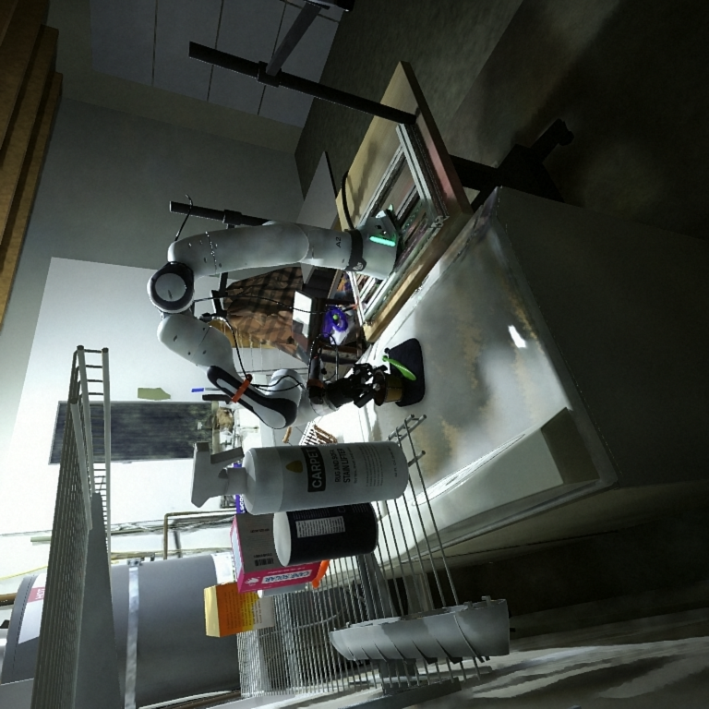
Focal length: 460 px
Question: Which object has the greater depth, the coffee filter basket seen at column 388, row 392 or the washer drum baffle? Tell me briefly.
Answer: Looks like the coffee filter basket.

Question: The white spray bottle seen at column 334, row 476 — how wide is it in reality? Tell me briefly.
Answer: About 0.077 m, judging by the image.

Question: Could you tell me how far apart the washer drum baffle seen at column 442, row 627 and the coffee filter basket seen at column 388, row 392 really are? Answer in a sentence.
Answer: The distance is about 0.716 m.

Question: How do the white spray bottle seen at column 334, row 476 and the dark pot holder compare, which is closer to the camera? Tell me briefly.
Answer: The white spray bottle, it seems.

